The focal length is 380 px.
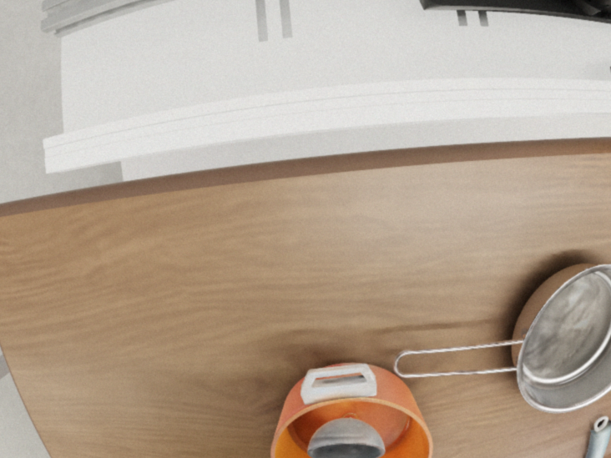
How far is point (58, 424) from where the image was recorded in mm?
240

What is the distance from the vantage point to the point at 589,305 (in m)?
0.190

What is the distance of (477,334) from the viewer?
0.199m

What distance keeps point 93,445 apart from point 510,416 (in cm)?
30.8

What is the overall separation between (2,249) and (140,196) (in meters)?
0.128

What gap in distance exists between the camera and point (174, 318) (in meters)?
0.210

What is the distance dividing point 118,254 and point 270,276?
0.091 meters

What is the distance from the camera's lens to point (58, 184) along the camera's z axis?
3.138 ft

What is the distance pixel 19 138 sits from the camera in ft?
3.082

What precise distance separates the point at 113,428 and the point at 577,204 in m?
0.340

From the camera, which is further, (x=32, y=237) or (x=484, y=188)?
(x=32, y=237)

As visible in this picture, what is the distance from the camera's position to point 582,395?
18.3 centimetres

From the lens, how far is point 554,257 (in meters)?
0.187

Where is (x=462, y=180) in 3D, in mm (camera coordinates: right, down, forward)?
(80, -24, 183)

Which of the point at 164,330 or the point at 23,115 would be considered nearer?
the point at 164,330

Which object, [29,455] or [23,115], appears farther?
[29,455]

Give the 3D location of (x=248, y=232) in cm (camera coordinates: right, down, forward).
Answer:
(-2.9, 0.2, 19.6)
